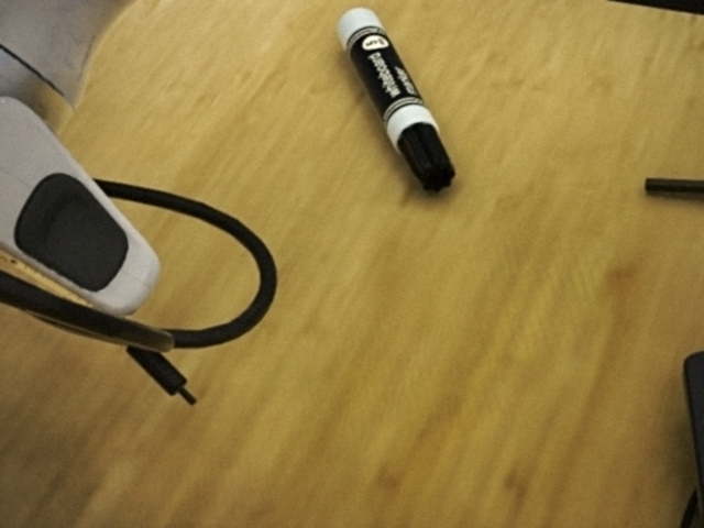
**From where this photo was taken, how far away is the point at (371, 421), in cm? Round it. Tell me briefly.**
The depth is 59 cm.

**What is the distance between the camera and the point at (321, 494), in cm? Round it. Tell me briefly.**
The point at (321, 494) sits about 57 cm away.

**How far back from the lens is the point at (443, 506), in cm? Round it. Tell me briefly.**
About 56 cm from the camera.

**Tell me how far into the scene the point at (144, 199) sits, measured from the camera. I need it in cm. Round it. Tell me briefly.**
Around 55 cm.

**quick q: the point at (340, 416) under 30 cm from the cam? Yes or no?**
no

**Who's farther from the camera here, the point at (119, 29) or the point at (34, 7)? Tell me briefly.**
Looks like the point at (119, 29).

**dist the point at (144, 199) to the point at (340, 416), in cm? Round it. Tell me briefly.**
Somewhere around 10 cm.

